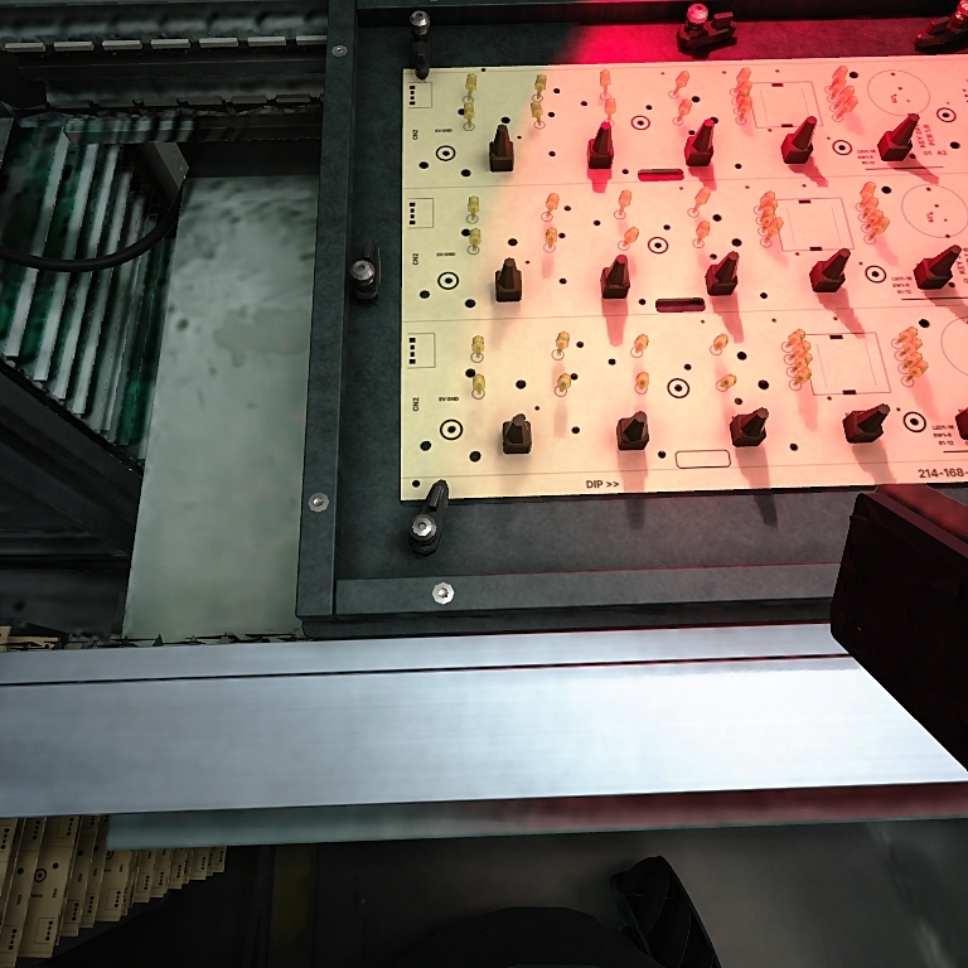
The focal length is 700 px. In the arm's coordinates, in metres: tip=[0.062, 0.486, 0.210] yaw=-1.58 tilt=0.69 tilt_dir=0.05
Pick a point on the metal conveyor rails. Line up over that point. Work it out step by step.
Metal conveyor rails: at (635, 719)
Going straight down, the gripper lands at: (461, 672)
Error right in the image ≈ 0.045 m
Error up in the image ≈ -0.013 m
Image right, in the arm's axes = (cos(yaw), sin(yaw)) = (cos(-1.58), sin(-1.58)) = (-0.009, -1.000)
Image up, in the arm's axes = (-sin(yaw), cos(yaw)) = (1.000, -0.009)
Move = error right × image right + error up × image up = 0.045 × (-0.009, -1.000) + (-0.013) × (1.000, -0.009) = (-0.013, -0.045) m
Goal = tip + move = (0.062, 0.486) + (-0.013, -0.045) = (0.049, 0.441) m
Length of the move = √((-0.013)² + (-0.045)²) = 0.047 m
Lined up before the move (within 0.02 m)? 0.047 ≥ 0.02, so no
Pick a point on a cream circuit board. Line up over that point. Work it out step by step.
Cream circuit board: at (857, 432)
Going straight down, the gripper lands at: (461, 672)
Error right in the image ≈ 0.115 m
Error up in the image ≈ 0.064 m
Image right, in the arm's axes = (cos(yaw), sin(yaw)) = (cos(-1.58), sin(-1.58)) = (-0.009, -1.000)
Image up, in the arm's axes = (-sin(yaw), cos(yaw)) = (1.000, -0.009)
Move = error right × image right + error up × image up = 0.115 × (-0.009, -1.000) + 0.064 × (1.000, -0.009) = (0.063, -0.116) m
Goal = tip + move = (0.062, 0.486) + (0.063, -0.116) = (0.125, 0.370) m
Length of the move = √(0.063² + (-0.116)²) = 0.132 m
Lined up before the move (within 0.02 m)? 0.132 ≥ 0.02, so no
